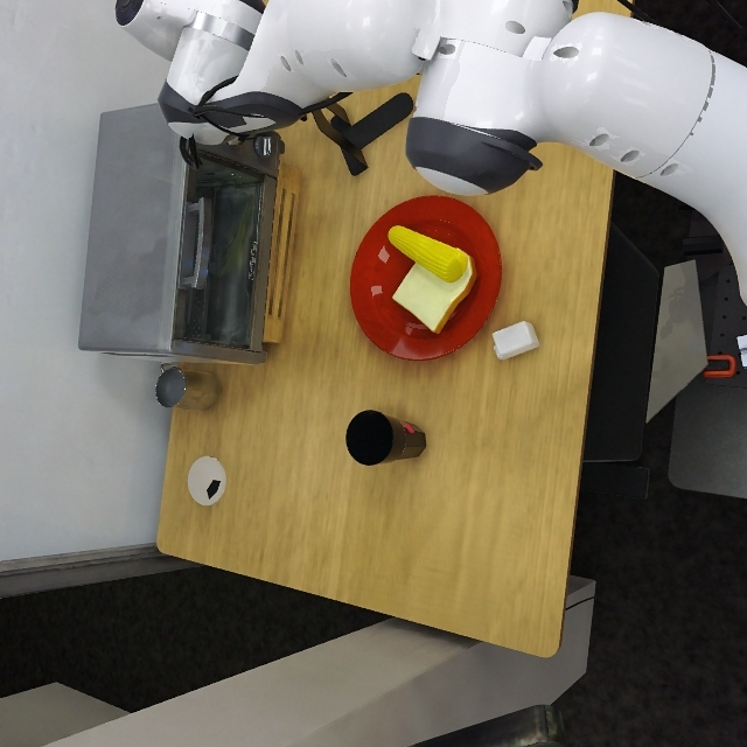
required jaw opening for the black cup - 7cm
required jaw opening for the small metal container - 7cm
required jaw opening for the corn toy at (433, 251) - 4cm
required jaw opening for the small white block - 4cm
